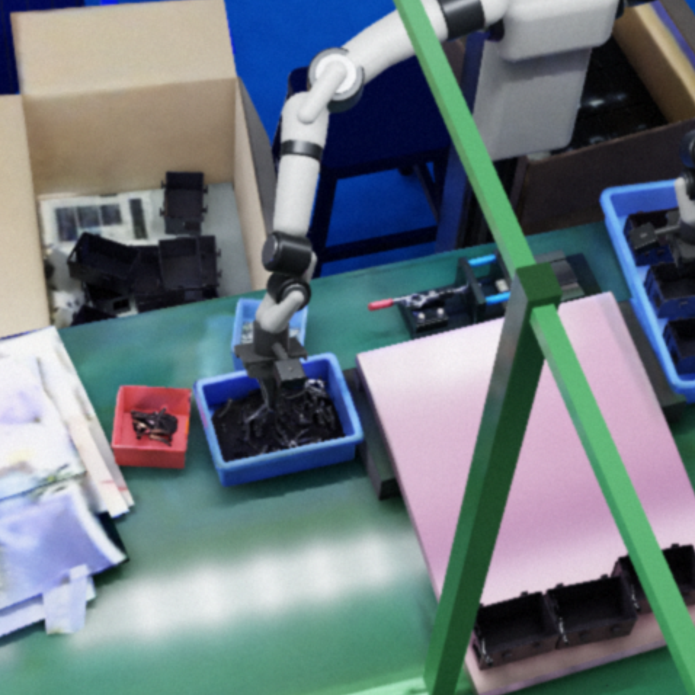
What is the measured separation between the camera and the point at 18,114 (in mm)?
3603

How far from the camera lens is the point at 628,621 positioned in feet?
9.341

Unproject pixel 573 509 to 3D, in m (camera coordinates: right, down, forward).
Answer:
(0.356, 0.256, 2.984)

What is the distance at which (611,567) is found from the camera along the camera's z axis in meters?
2.958

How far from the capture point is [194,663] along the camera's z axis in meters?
2.856

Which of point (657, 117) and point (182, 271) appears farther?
point (657, 117)

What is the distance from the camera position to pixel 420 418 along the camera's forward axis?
3011 mm

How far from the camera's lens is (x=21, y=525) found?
294.2 cm

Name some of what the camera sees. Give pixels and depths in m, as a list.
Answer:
- black open-top container [582, 617]: 2.905 m
- black housing [185, 281]: 3.714 m

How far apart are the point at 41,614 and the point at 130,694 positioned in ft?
0.611

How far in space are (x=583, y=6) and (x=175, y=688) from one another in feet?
4.097

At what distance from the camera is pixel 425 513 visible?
9.675 feet

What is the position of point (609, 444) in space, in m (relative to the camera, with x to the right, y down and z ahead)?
(0.267, 0.098, 1.925)

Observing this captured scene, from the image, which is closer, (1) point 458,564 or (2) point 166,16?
(1) point 458,564

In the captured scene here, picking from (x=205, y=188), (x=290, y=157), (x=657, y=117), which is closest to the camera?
(x=290, y=157)

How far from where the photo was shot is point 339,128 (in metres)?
3.917

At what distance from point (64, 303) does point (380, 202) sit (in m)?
0.938

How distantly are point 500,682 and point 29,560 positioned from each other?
0.742 m
